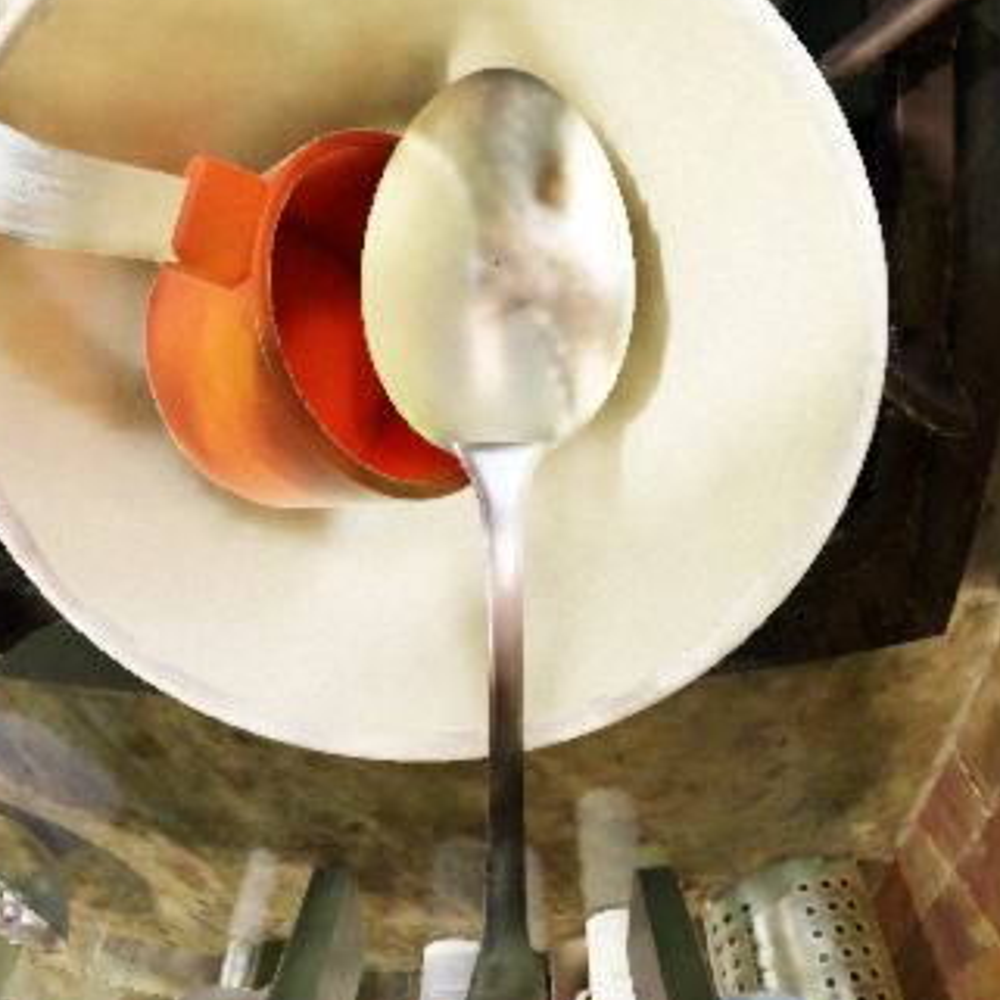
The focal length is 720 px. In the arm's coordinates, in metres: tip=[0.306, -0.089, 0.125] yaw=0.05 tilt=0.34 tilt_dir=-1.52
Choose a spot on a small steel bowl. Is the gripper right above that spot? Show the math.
Small steel bowl: at (17, 889)
Where the gripper would land: (499, 489)
Offset right in the picture ≈ -0.270 m
Offset up in the picture ≈ -0.245 m
Picture right, in the arm's axes = (cos(yaw), sin(yaw)) = (cos(0.05), sin(0.05)) = (0.999, 0.050)
Picture up, in the arm's axes = (-sin(yaw), cos(yaw)) = (-0.050, 0.999)
Move = offset right * picture right + offset up * picture up = -0.270 * (0.999, 0.050) + (-0.245) * (-0.050, 0.999) = (-0.257, -0.258) m
Target = tip + move = (0.306, -0.089) + (-0.257, -0.258) = (0.049, -0.347) m
Distance to move = sqrt((-0.257)^2 + (-0.258)^2) = 0.364 m
Lined up (within 0.02 m)? 0.364 >= 0.02, so no
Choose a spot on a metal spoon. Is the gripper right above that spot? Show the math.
Metal spoon: at (528, 294)
Where the gripper would land: (499, 489)
Offset right in the picture ≈ 0.005 m
Offset up in the picture ≈ 0.084 m
Picture right, in the arm's axes = (cos(yaw), sin(yaw)) = (cos(0.05), sin(0.05)) = (0.999, 0.050)
Picture up, in the arm's axes = (-sin(yaw), cos(yaw)) = (-0.050, 0.999)
Move = offset right * picture right + offset up * picture up = 0.005 * (0.999, 0.050) + 0.084 * (-0.050, 0.999) = (0.001, 0.084) m
Target = tip + move = (0.306, -0.089) + (0.001, 0.084) = (0.307, -0.005) m
Distance to move = sqrt(0.001^2 + 0.084^2) = 0.084 m
Lined up (within 0.02 m)? 0.084 >= 0.02, so no
